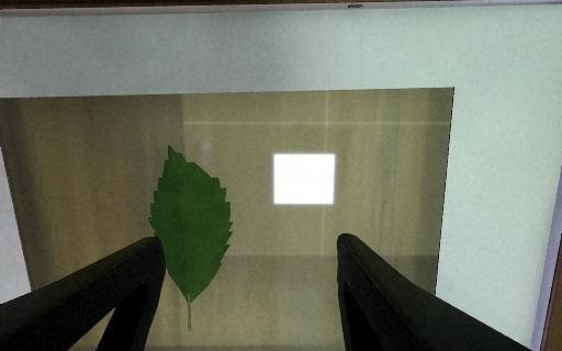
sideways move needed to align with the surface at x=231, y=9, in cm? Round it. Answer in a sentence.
To be in line with the surface at x=231, y=9, the fingertips should slide 1 centimetre left.
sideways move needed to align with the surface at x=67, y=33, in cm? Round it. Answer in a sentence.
To be in line with the surface at x=67, y=33, the fingertips should slide 8 centimetres left.
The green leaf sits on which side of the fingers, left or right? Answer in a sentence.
In the photo, the green leaf is found to the left of the gripper.
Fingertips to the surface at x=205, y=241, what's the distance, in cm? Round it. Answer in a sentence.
The surface at x=205, y=241 is located 5 centimetres from the end effector's fingertips.
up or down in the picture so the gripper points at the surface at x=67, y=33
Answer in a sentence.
In the camera picture, the vertical way to aim at the surface at x=67, y=33 is up.
